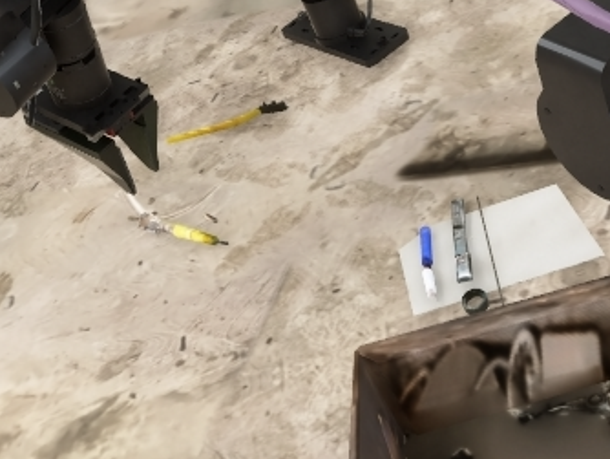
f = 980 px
Relative to the camera, the white paper at [546, 216] sits at a depth of 86.0 cm.
Point [203, 240] is at a depth of 103.7 cm.
The segment joining the white paper at [546, 216] and point [55, 39] has a length of 45.8 cm.
